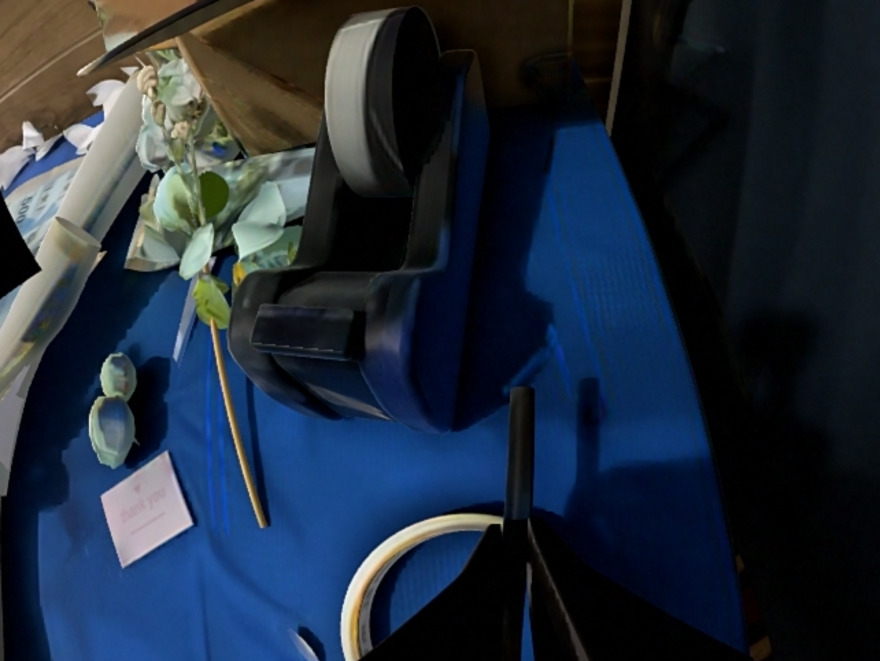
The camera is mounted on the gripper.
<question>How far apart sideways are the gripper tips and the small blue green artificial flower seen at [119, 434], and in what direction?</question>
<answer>17.5 cm to the left</answer>
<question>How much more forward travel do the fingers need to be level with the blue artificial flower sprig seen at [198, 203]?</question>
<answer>11.1 cm</answer>
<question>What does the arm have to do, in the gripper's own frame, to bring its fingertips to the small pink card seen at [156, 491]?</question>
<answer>16.1 cm to the left, 3.7 cm down and 4.4 cm forward</answer>
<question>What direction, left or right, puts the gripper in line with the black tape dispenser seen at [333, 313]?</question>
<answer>left</answer>
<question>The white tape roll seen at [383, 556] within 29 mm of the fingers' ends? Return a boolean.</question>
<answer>false</answer>
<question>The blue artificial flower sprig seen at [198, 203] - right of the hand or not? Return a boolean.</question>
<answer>false</answer>
